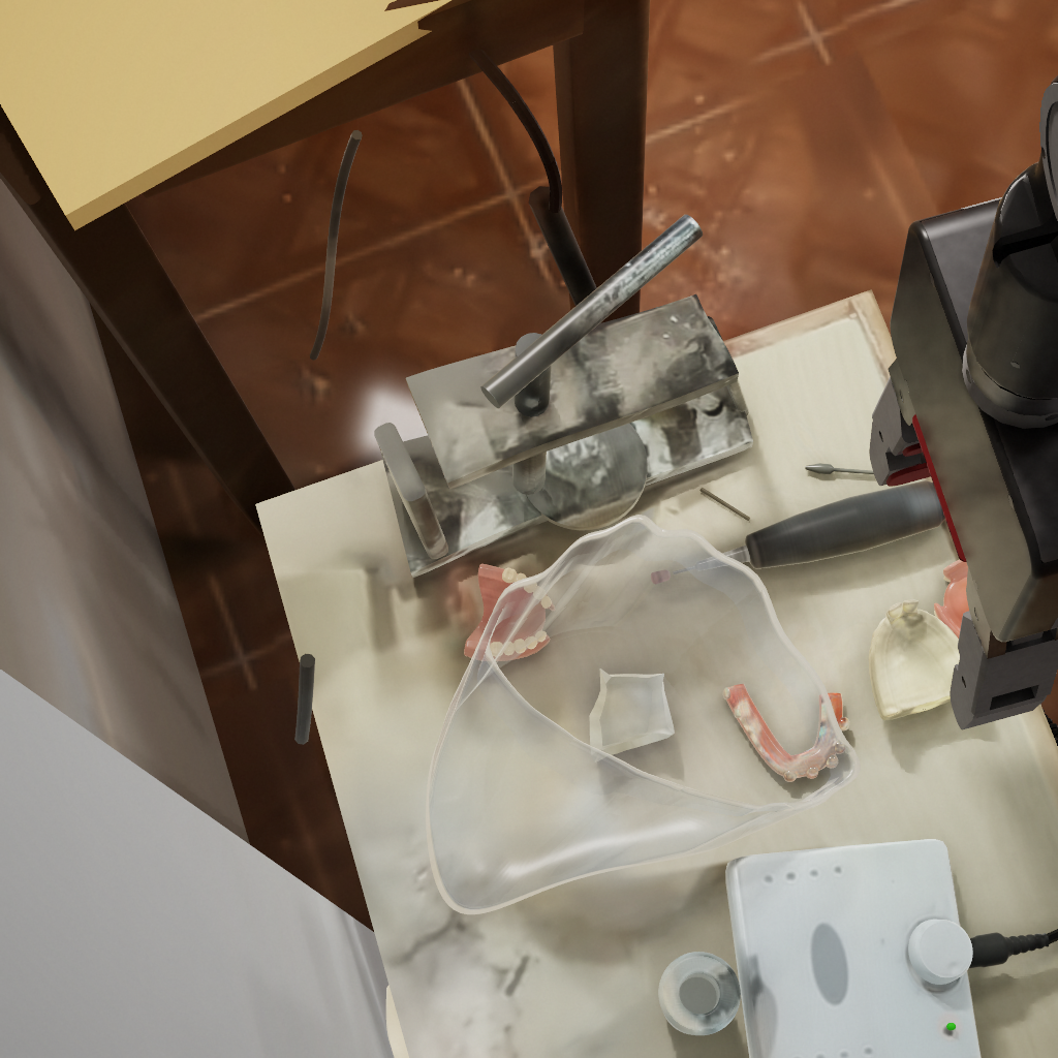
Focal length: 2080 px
1. How broad is the whitish hollow cylinder, in centimeters? Just the number.
4.0
2. If I drew a straight line from the whitish hollow cylinder @ (704, 999) to the metal denture press @ (587, 386), how long would it be, in centimeters? Just the number.
31.5
